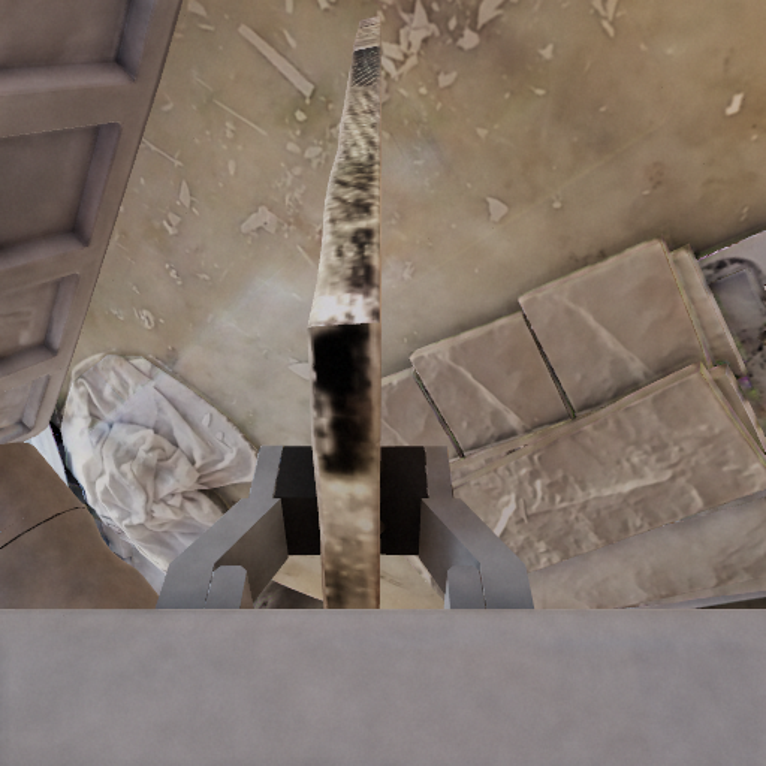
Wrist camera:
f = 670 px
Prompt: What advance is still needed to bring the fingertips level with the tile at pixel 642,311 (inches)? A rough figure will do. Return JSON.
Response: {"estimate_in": 11}

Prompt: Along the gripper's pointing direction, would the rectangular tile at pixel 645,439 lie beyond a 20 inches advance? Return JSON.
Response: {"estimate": false}

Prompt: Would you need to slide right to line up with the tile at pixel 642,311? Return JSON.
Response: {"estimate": true}

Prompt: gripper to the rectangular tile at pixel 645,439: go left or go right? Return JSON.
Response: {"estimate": "right"}

